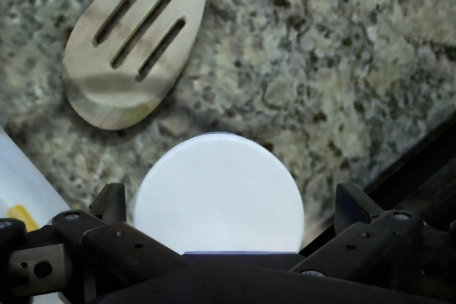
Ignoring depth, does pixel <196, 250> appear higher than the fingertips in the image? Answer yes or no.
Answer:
no
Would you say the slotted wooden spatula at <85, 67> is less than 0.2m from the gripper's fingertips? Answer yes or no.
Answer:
yes
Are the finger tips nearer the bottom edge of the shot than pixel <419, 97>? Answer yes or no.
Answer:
yes
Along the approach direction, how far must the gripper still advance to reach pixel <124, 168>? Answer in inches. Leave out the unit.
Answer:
2
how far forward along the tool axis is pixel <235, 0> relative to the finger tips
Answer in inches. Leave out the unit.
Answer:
3
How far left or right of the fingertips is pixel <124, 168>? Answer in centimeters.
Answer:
left 6
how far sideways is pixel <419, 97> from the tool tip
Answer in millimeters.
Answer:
right 110
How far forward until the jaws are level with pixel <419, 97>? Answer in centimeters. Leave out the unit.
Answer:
6
